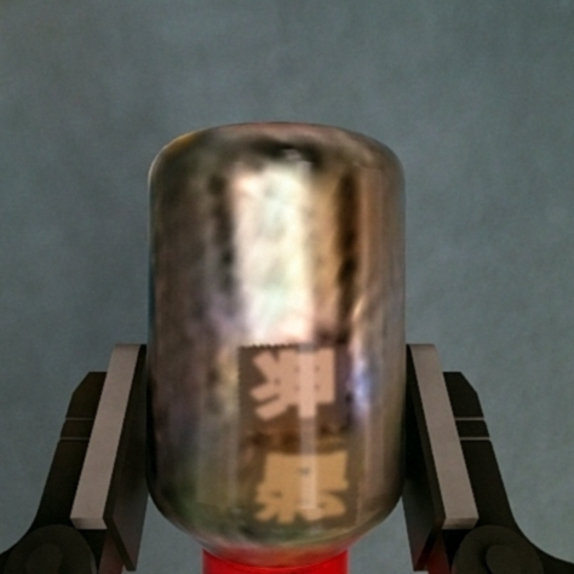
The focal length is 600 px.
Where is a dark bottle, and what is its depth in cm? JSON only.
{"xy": [268, 207], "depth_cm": 9.5}
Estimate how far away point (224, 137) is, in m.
0.097
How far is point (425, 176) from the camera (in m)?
0.317
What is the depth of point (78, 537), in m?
0.090
